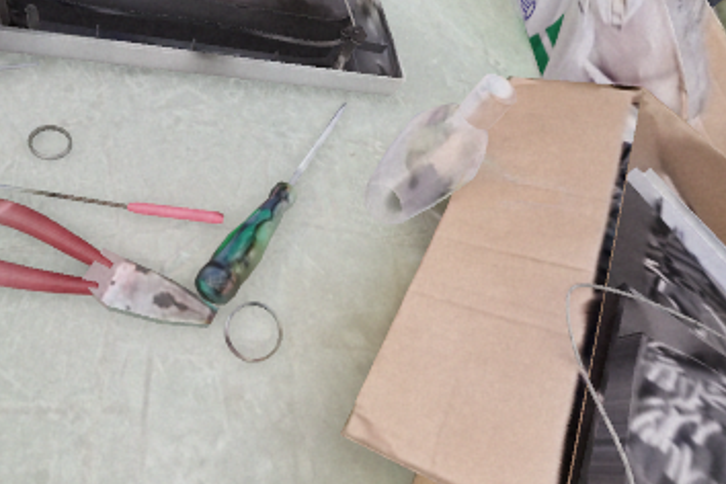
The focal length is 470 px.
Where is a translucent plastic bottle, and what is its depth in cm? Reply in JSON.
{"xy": [415, 177], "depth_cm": 36.6}
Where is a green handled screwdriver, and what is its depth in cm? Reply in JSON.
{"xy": [263, 220], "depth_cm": 36.8}
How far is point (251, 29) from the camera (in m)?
0.42
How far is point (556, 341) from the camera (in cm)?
27.2
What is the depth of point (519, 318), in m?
0.29
